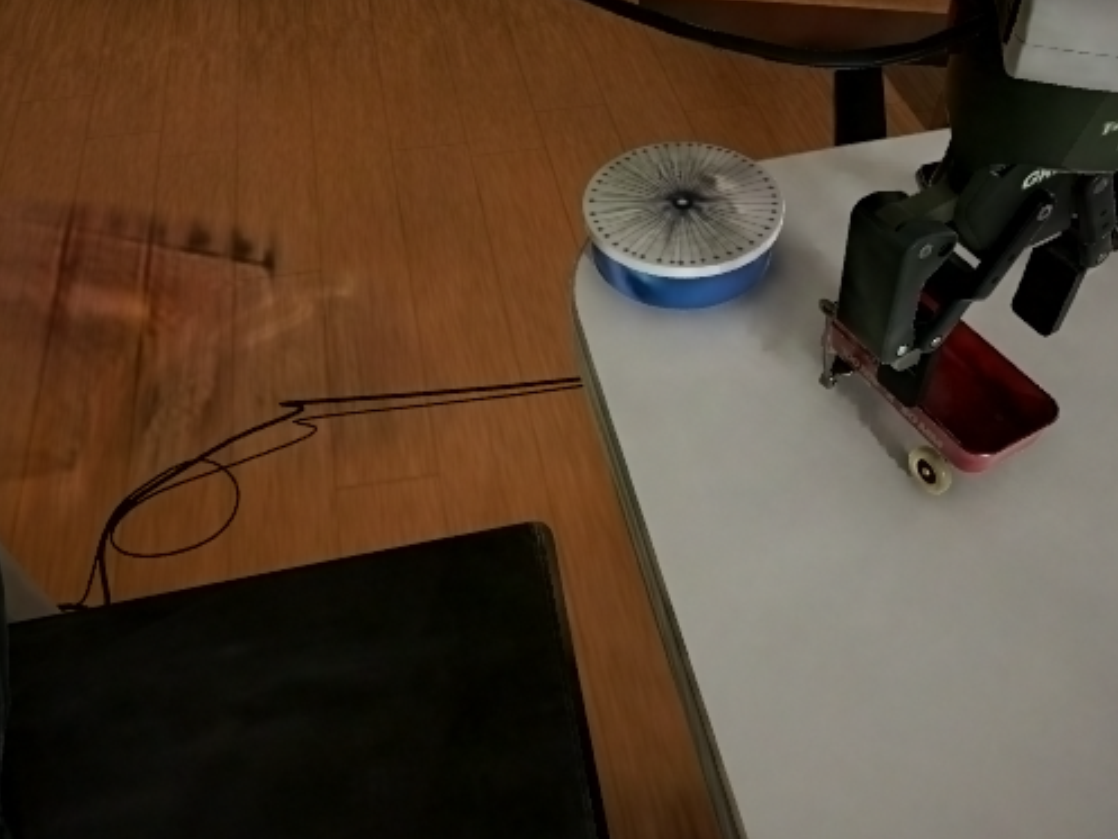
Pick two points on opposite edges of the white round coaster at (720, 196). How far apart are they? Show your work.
Physical size: about 10.2 cm
Opposite edges: (582, 210), (784, 210)
Apparent size = 784 - 582 = 202 px
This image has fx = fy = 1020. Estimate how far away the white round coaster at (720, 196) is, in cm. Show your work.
Distance from the camera = focal length * physical size / apparent size = 1020 * 10.2 / 202 = 51.5 cm
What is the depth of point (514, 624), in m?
0.640
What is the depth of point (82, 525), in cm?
129.5
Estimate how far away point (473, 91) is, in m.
1.928
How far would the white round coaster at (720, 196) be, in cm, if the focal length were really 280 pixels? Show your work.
Distance from the camera = focal length * physical size / apparent size = 280 * 10.2 / 202 = 14.1 cm
